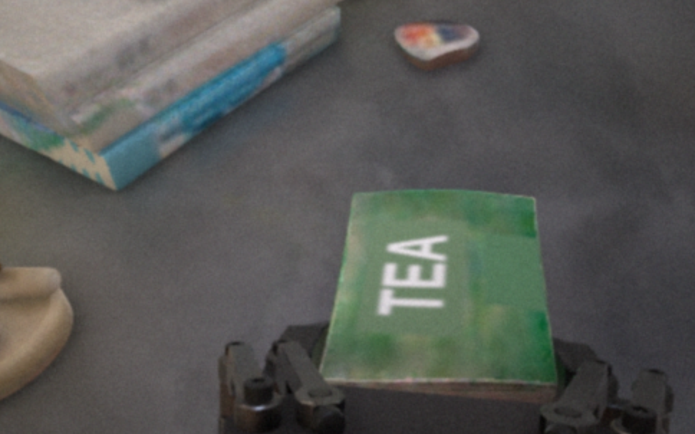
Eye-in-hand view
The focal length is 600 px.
Prompt: Compute the depth of pixel (669, 20) in camera coordinates. Report lengths in cm.
Response: 46 cm.

Prompt: What's the camera's distance to the blue book at (117, 176), in cm?
Response: 36 cm.

Prompt: Can you tell how far pixel (656, 105) is from the camera, in cm?
Response: 39 cm.

Prompt: Tell me the distance from the camera to pixel (229, 68). Report lengths in cm.
Response: 40 cm.

